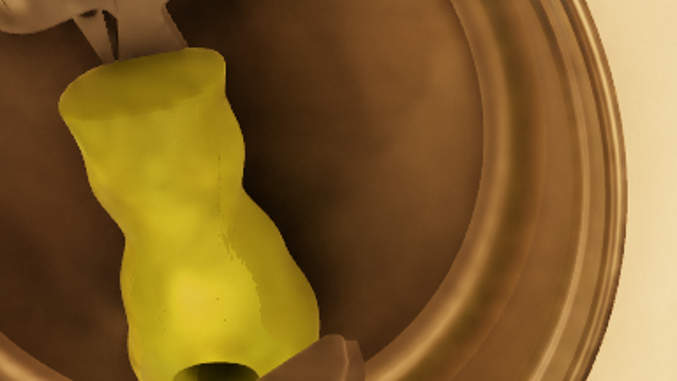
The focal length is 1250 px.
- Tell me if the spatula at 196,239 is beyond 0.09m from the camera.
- Yes.
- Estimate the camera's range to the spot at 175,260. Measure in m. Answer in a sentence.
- From the viewpoint of this photo, the spot at 175,260 is 0.14m away.
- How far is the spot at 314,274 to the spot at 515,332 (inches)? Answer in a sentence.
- distance from the spot at 314,274 to the spot at 515,332 is roughly 1in
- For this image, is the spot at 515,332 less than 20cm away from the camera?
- Yes.
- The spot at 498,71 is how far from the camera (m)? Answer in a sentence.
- The camera sees the spot at 498,71 at a depth of 0.15m.
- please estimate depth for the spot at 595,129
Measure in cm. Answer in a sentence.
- The estimated depth of the spot at 595,129 from the camera is 13cm.
